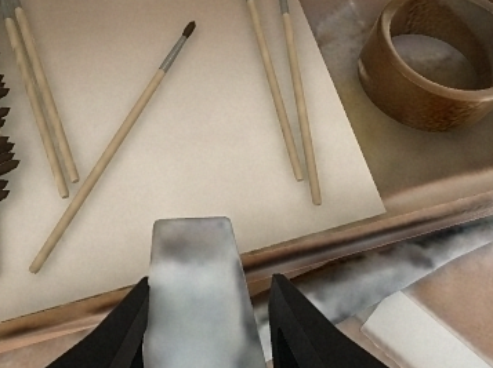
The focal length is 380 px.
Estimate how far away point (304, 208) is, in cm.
23.0
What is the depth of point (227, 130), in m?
0.250
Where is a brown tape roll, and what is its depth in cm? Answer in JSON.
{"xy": [486, 51], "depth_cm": 26.4}
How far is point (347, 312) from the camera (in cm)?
20.4
